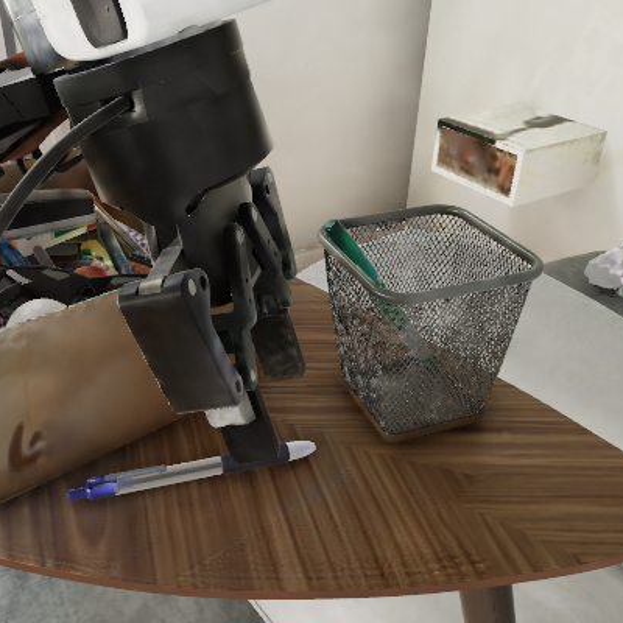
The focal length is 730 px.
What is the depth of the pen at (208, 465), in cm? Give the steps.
Actual size ≈ 14.0 cm
Edge pixels: (67, 493), (314, 445)
Size in pixels = √((314 − 67)² + (493 − 445)²) = 252 px
Distance from the camera = focal length × actual size ÷ size in pixels = 730 × 14.0 ÷ 252 = 40.6 cm
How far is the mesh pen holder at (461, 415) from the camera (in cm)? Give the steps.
Actual size ≈ 13.6 cm
Edge pixels: (422, 205), (460, 424)
Size in pixels = √((460 − 422)² + (424 − 205)²) = 222 px
Distance from the camera = focal length × actual size ÷ size in pixels = 730 × 13.6 ÷ 222 = 44.7 cm
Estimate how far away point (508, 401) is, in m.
0.468
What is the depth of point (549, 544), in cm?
36.8
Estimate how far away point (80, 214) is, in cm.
50.5
